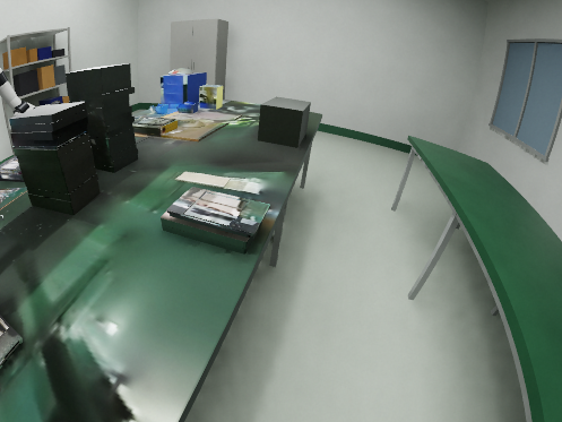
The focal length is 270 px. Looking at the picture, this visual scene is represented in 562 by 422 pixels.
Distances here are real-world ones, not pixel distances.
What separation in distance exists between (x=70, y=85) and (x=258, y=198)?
901 mm

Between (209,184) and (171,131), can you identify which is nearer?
(209,184)

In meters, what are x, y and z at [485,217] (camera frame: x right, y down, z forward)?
(0.997, 0.021, 1.074)

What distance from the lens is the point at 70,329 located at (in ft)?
1.274

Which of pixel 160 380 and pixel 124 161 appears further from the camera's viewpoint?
pixel 124 161

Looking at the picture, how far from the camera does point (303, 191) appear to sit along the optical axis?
2.609 metres

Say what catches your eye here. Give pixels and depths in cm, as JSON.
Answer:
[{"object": "flat rectangular box", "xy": [201, 201], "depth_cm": 74.1}]

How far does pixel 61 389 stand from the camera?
28.4 centimetres

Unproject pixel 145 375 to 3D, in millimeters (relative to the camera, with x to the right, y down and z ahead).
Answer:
(-224, 279, 363)

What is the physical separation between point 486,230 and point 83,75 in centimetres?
176.1

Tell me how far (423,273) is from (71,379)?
66.69 inches

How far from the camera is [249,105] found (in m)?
2.270

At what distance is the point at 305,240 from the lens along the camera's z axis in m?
1.972

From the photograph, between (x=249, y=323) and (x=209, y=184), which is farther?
(x=249, y=323)

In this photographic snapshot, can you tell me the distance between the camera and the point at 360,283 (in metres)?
1.665

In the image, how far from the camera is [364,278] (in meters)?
1.705

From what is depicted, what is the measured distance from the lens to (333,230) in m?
2.128

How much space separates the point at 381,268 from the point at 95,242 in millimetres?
1731
